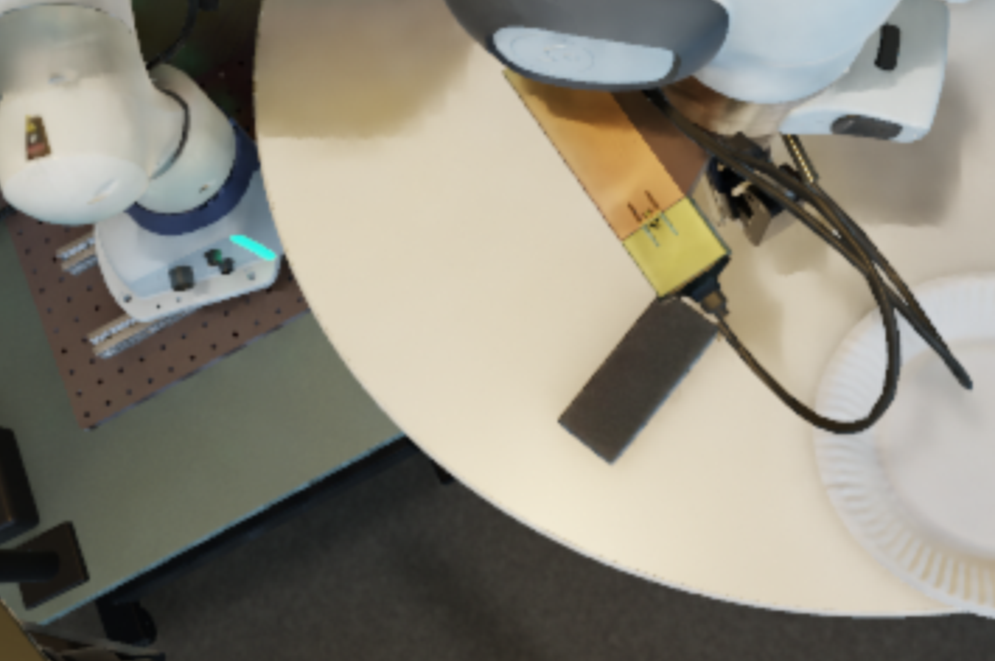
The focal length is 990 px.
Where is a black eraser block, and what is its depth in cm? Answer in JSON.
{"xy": [657, 348], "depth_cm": 70.1}
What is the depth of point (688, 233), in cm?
45.9
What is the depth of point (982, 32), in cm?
74.2
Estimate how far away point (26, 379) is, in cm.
106.4
